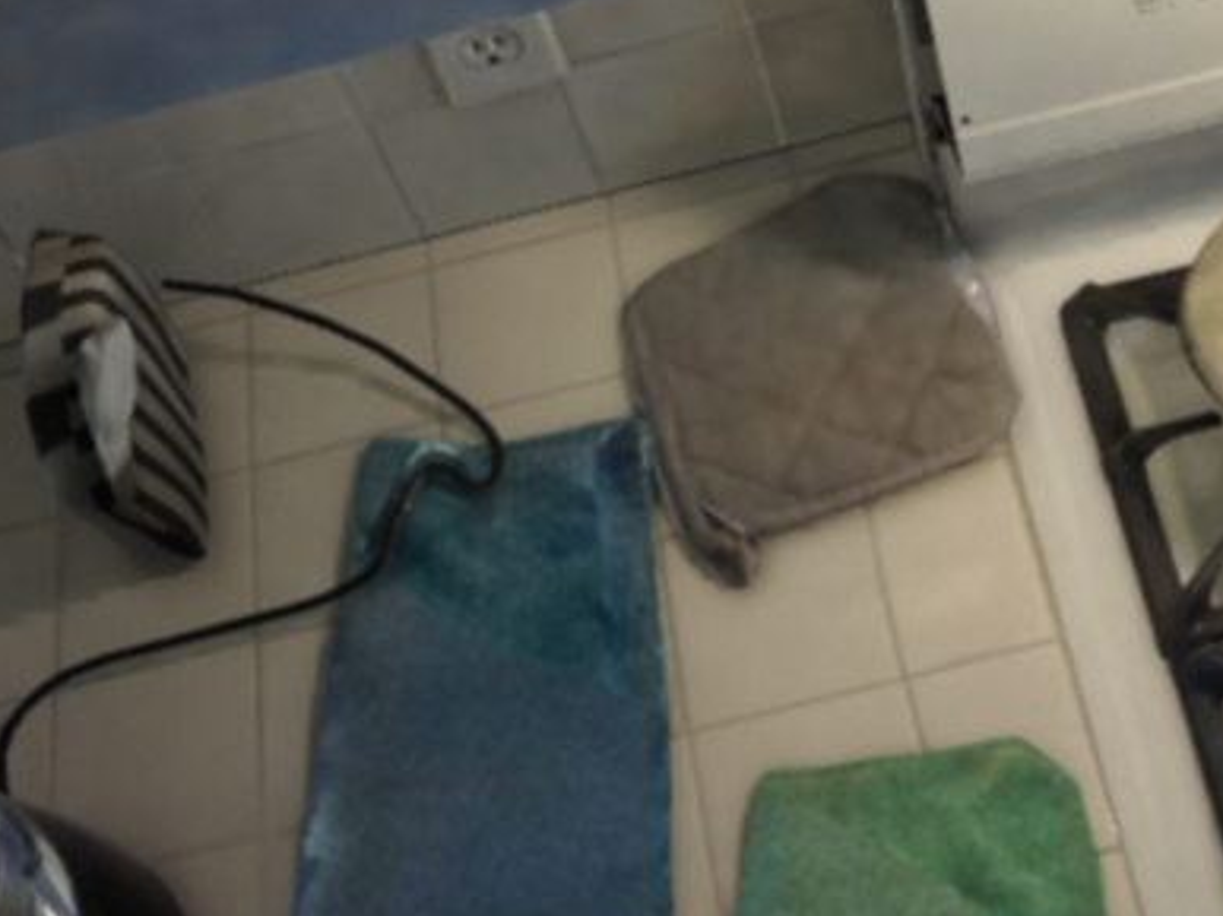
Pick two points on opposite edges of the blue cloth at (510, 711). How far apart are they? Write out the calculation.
Real size ≈ 18.0 cm
Opposite edges: (323, 715), (671, 709)
Size in the image = √((671 - 323)² + (715 - 709)²) = 348 px
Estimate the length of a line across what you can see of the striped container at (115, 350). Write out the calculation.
Real size ≈ 17.7 cm
Opposite edges: (79, 234), (138, 557)
Size in the image = √((138 - 79)² + (557 - 234)²) = 328 px
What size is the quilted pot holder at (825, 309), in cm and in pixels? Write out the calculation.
Real size ≈ 20.8 cm
Opposite edges: (652, 456), (982, 272)
Size in the image = √((982 - 652)² + (456 - 272)²) = 378 px
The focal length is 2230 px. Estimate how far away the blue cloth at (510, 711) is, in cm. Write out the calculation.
Depth = focal length × real size / size in the image = 2230 × 18.0 / 348 = 115.3 cm
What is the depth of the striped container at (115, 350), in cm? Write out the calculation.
Depth = focal length × real size / size in the image = 2230 × 17.7 / 328 = 120.3 cm
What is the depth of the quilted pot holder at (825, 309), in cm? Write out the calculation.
Depth = focal length × real size / size in the image = 2230 × 20.8 / 378 = 122.7 cm
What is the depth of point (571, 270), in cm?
130.3
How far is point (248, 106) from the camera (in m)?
1.222
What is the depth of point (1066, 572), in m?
1.140
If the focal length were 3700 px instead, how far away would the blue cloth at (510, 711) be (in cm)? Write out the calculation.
Depth = focal length × real size / size in the image = 3700 × 18.0 / 348 = 191.4 cm
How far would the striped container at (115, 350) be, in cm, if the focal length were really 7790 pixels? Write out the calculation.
Depth = focal length × real size / size in the image = 7790 × 17.7 / 328 = 420.4 cm
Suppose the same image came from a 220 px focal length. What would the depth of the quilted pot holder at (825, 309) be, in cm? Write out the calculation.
Depth = focal length × real size / size in the image = 220 × 20.8 / 378 = 12.1 cm
